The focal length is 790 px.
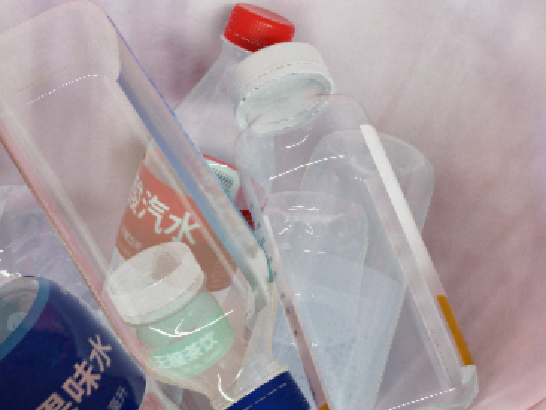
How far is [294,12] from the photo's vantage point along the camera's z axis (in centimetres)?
36.0

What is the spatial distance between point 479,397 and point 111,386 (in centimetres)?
12.3

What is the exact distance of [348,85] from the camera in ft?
1.23

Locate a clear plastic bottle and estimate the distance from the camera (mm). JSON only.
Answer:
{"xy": [203, 312], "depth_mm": 263}

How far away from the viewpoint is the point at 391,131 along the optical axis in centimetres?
36.9

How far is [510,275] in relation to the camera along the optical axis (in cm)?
29.3

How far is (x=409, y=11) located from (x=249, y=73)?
2.97 inches

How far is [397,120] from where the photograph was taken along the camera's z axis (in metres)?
0.36

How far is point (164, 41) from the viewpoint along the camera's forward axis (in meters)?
0.37

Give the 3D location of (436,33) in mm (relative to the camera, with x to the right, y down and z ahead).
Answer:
(66, -69, 328)

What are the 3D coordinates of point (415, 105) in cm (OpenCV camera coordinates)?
(6.2, -4.3, 35.2)

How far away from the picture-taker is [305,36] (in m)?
0.37

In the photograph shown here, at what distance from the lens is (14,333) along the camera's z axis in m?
0.25
